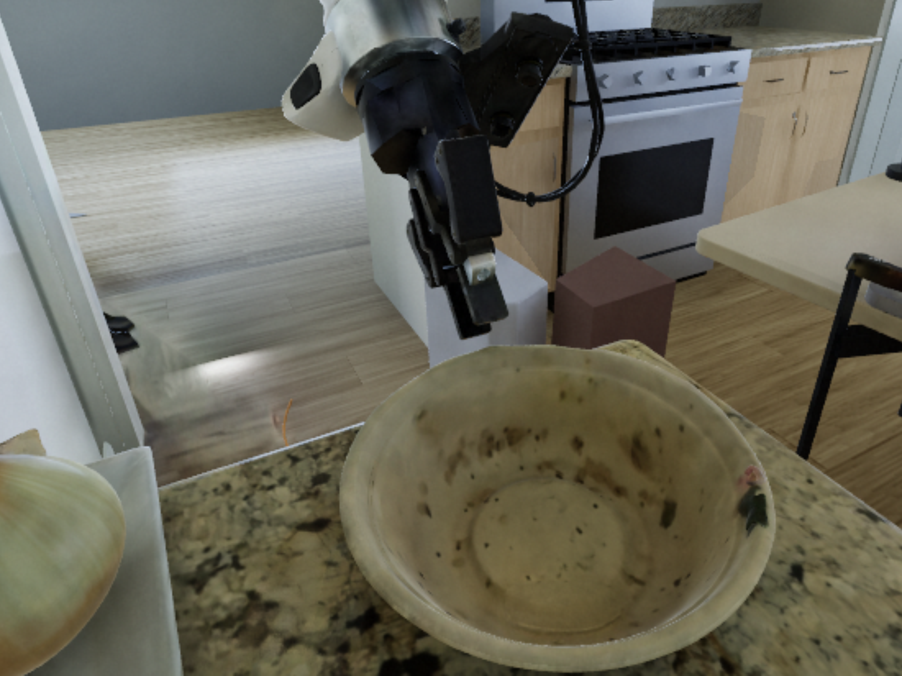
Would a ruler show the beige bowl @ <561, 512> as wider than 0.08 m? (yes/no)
Yes.
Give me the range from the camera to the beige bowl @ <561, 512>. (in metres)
0.348 m.
